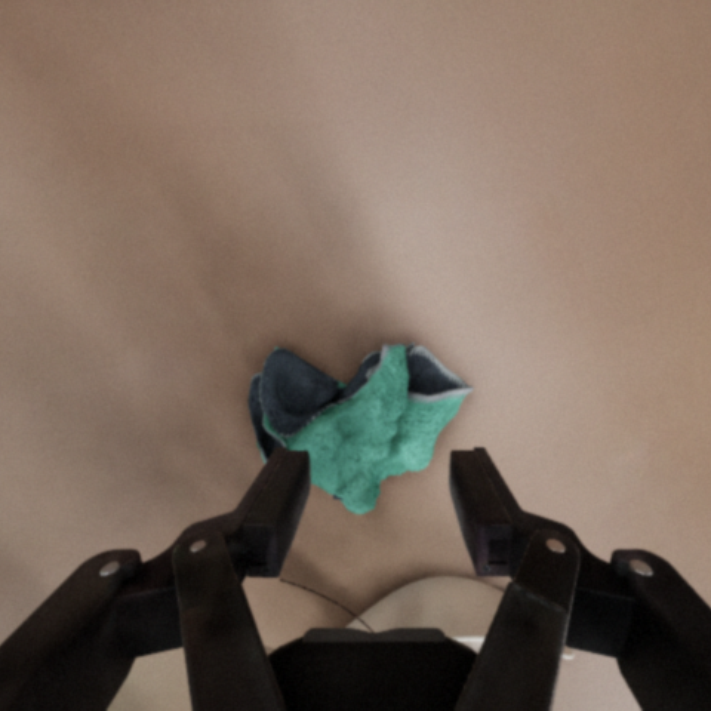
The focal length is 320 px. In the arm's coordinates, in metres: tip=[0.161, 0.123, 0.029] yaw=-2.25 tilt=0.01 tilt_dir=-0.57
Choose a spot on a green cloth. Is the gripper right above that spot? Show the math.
Green cloth: at (390, 402)
Going straight down, the gripper lands at: (381, 410)
Offset right in the image ≈ 0.006 m
Offset up in the image ≈ 0.004 m
Image right, in the arm's axes = (cos(yaw), sin(yaw)) = (cos(-2.25), sin(-2.25)) = (-0.628, -0.778)
Image up, in the arm's axes = (-sin(yaw), cos(yaw)) = (0.778, -0.628)
Move = offset right × image right + offset up × image up = 0.006 × (-0.628, -0.778) + 0.004 × (0.778, -0.628) = (-0.001, -0.007) m
Goal = tip + move = (0.161, 0.123) + (-0.001, -0.007) = (0.160, 0.116) m
Distance to move = √((-0.001)² + (-0.007)²) = 0.007 m
Lined up (within 0.02 m)? 0.007 < 0.02, so yes
